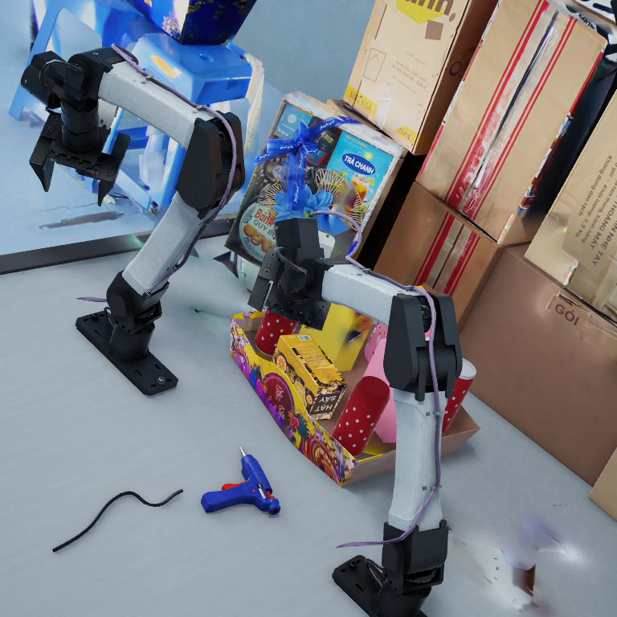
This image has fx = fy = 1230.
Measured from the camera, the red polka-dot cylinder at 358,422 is 1.92 metres away.
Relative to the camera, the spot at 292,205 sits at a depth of 2.36 metres.
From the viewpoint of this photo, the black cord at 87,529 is 1.70 metres away.
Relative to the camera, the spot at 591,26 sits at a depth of 1.98 metres.
